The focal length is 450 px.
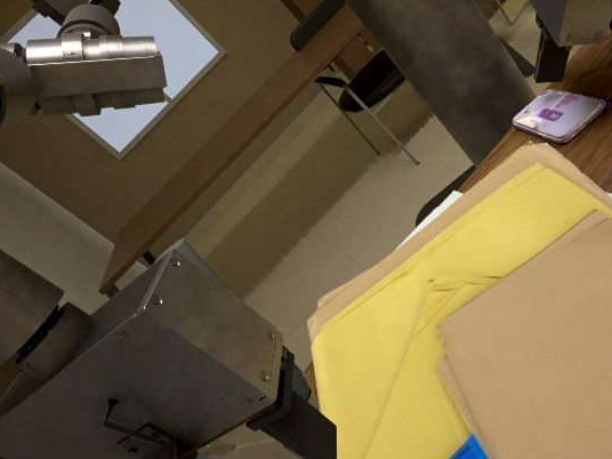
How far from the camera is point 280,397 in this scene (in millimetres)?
246

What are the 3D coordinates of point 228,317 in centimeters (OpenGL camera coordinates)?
(-3.9, -4.4, -23.9)

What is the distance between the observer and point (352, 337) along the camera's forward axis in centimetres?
47.6

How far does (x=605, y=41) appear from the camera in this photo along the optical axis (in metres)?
0.55

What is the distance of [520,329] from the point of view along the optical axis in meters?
0.33

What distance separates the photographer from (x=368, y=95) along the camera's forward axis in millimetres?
2074

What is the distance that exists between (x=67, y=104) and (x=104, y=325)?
271 millimetres

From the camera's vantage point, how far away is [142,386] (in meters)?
0.23

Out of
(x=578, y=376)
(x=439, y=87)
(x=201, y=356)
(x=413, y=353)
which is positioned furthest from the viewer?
(x=439, y=87)

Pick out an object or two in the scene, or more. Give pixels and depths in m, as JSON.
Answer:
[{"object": "brown envelope", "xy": [577, 423], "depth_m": 0.262}]

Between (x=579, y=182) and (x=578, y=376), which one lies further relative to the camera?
(x=579, y=182)

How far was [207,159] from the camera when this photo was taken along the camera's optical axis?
6.781 feet

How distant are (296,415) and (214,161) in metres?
1.73

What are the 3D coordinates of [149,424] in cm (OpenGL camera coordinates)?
(-8.0, -9.9, -24.6)

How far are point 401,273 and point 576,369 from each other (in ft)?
0.70

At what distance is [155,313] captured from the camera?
8.03 inches

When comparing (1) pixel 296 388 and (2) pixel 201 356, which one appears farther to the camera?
(1) pixel 296 388

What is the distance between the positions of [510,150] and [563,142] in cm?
7.3
